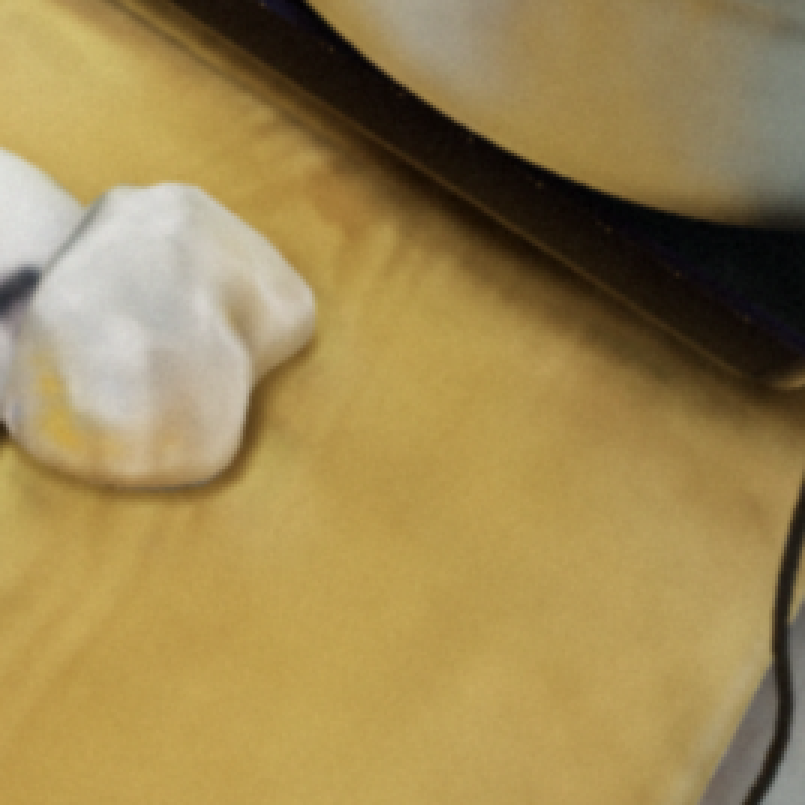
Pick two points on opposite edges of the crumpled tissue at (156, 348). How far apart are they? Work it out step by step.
Real size ≈ 5.7 cm
Opposite edges: (42, 275), (245, 405)
Size in pixels = √((245 − 42)² + (405 − 275)²) = 241 px
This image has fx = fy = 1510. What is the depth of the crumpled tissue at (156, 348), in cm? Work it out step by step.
Depth = focal length × real size ÷ size in pixels = 1510 × 5.7 ÷ 241 = 35.7 cm
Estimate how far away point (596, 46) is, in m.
0.37
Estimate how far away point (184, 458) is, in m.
0.36
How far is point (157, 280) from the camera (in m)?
0.37
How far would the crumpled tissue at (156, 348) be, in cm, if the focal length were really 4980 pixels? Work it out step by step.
Depth = focal length × real size ÷ size in pixels = 4980 × 5.7 ÷ 241 = 117.8 cm
